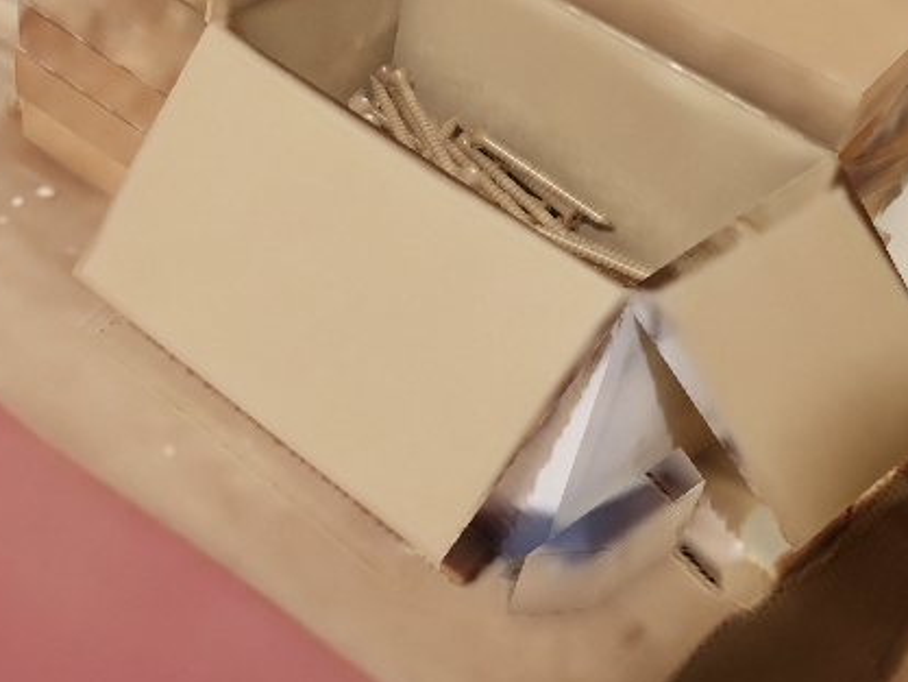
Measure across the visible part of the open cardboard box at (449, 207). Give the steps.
Actual size ≈ 19.1 cm
Opposite edges: (206, 13), (836, 517)
Size in pixels = √((836 - 206)² + (517 - 13)²) = 807 px
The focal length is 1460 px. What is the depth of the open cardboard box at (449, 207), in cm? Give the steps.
Depth = focal length × actual size / size in pixels = 1460 × 19.1 / 807 = 34.6 cm
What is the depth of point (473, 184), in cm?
40.3
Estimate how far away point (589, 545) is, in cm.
35.0
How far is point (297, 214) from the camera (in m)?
0.35
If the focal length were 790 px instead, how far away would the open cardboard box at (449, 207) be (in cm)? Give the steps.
Depth = focal length × actual size / size in pixels = 790 × 19.1 / 807 = 18.7 cm
